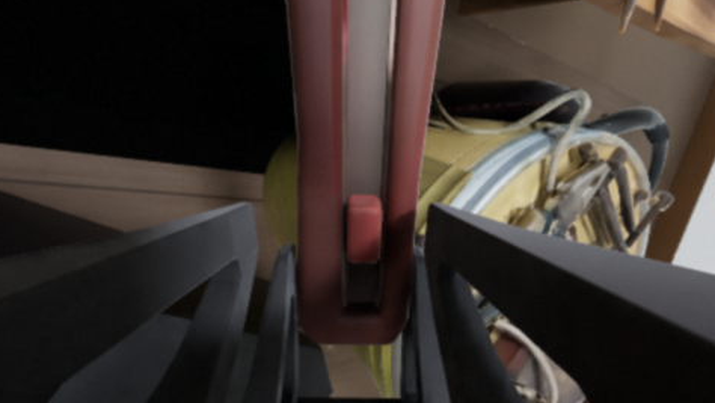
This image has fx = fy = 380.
### For the red utility knife at (364, 27) and the surface at (486, 136), which is farther from the camera?
surface at (486, 136)

### Find the distance between the surface at (501, 49) and the camera. Measure in cm. Number only.
88.9

### The surface at (361, 254) — depth (cm)? Number only.
10.1

### How much more remote from the camera is the surface at (552, 129) than the surface at (343, 273) (cm)? Number only.
25.4

### Please report the distance between the lens and the surface at (187, 359). Measure in cm. Number only.
6.8

### please estimate depth for the surface at (0, 115)
Measure in cm. Number only.
47.7

### Now find how far the red utility knife at (364, 27) is from the surface at (361, 254). Measure in cm. Number only.
5.5

